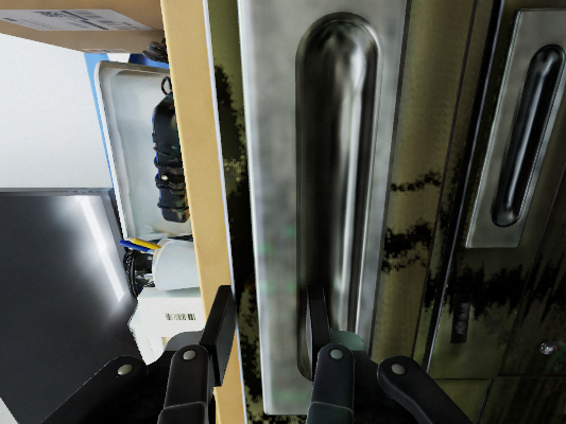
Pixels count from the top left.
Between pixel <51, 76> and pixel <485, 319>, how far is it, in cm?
Roughly 130.7 cm
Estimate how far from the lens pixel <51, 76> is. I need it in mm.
Roughly 1083 mm
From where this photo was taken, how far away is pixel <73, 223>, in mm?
Roughly 1047 mm
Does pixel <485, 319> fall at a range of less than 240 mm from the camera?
Nope
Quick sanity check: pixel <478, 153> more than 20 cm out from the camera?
Yep
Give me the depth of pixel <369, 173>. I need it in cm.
Roughly 12.0 cm
